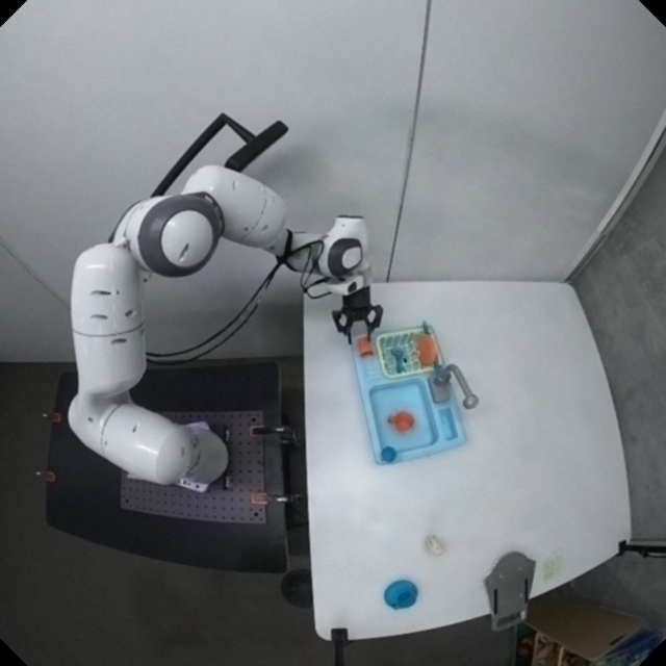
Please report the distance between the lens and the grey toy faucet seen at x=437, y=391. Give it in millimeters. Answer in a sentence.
The camera's distance to the grey toy faucet seen at x=437, y=391 comes out to 833 millimetres.
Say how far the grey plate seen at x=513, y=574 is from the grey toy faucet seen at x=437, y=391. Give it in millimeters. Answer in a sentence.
Going straight from the grey plate seen at x=513, y=574 to the grey toy faucet seen at x=437, y=391 covers 660 millimetres.
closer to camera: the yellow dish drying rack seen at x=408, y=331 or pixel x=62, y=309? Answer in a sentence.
Of pixel x=62, y=309 and the yellow dish drying rack seen at x=408, y=331, the one nearer the lens is the yellow dish drying rack seen at x=408, y=331.
